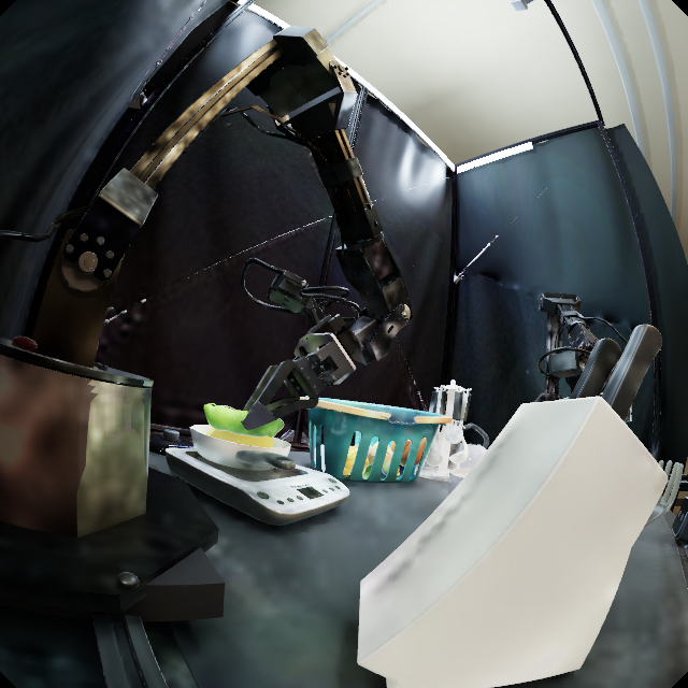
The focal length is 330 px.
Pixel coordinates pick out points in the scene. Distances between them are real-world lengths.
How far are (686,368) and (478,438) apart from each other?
750 millimetres

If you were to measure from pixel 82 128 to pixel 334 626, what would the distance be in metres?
0.608

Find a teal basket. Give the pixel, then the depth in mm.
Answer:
(338, 426), 483 mm

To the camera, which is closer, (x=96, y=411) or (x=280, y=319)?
(x=96, y=411)

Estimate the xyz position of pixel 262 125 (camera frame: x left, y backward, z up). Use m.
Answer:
(0.214, -0.712, 0.577)

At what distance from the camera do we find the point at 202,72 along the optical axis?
1.921 ft

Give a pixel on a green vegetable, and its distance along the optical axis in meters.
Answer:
[227,419], 0.315 meters

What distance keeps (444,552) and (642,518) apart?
0.089 meters

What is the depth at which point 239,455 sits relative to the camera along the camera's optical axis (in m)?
0.292

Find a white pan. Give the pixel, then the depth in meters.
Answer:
(241, 456), 0.289 meters

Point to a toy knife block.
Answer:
(568, 491)

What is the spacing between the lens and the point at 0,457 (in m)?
0.072

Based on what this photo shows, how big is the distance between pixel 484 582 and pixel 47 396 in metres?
0.176

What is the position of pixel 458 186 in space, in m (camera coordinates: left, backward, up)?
(-0.530, -1.334, 0.730)

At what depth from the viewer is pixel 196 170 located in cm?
60.3

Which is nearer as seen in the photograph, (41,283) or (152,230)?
(41,283)

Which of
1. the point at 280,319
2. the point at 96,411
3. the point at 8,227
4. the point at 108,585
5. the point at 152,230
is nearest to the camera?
the point at 108,585

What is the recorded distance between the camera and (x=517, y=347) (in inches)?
39.58

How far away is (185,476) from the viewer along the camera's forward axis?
11.65 inches

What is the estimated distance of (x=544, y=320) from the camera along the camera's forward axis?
954 millimetres

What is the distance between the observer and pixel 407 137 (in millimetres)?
1153
